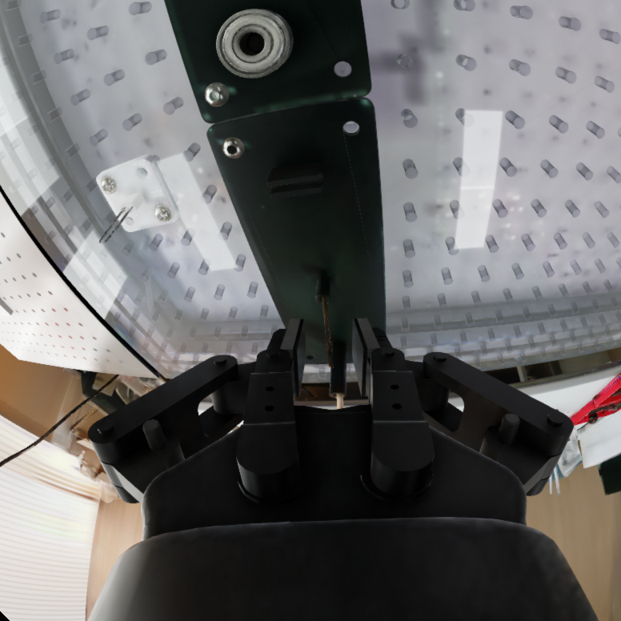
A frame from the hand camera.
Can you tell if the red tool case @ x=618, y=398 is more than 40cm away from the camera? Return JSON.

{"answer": true}

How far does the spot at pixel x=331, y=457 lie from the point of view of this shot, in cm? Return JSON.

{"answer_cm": 6.6}

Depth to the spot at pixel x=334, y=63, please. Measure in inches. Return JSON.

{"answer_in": 3.5}

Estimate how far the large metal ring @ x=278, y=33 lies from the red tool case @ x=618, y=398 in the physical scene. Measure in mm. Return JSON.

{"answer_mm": 920}

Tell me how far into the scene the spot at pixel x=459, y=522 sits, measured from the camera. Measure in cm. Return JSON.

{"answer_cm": 2.5}

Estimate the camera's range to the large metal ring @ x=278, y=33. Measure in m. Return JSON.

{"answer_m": 0.069}

